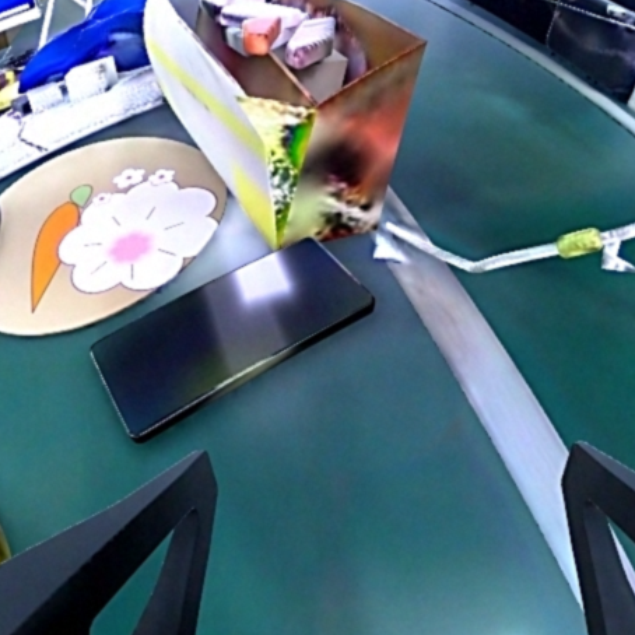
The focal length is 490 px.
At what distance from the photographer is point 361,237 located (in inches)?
12.95

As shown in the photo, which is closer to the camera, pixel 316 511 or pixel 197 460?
pixel 197 460

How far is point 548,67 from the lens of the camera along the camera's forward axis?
23.75 inches

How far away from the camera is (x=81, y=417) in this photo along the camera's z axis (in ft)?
0.788

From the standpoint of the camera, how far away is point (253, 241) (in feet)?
1.065

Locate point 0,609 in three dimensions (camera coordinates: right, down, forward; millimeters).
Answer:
(-44, 36, 47)

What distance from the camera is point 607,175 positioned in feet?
1.374

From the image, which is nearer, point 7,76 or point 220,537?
point 220,537

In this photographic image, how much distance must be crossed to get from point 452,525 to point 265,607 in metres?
0.095

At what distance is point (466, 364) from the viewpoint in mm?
263

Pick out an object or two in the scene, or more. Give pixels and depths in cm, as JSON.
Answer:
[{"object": "black phone", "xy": [302, 286], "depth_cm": 28.5}, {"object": "white power strip", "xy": [9, 133], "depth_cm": 38.4}, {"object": "open box", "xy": [353, 133], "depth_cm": 26.2}]

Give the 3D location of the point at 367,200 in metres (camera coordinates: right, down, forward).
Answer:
(0.031, -0.076, 0.307)

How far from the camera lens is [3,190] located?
14.98 inches

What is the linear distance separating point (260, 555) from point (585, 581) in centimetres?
15.0

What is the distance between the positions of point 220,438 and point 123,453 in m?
0.052

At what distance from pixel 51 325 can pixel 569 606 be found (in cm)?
33.1

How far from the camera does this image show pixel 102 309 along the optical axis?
28.4 cm

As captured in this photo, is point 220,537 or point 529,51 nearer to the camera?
point 220,537
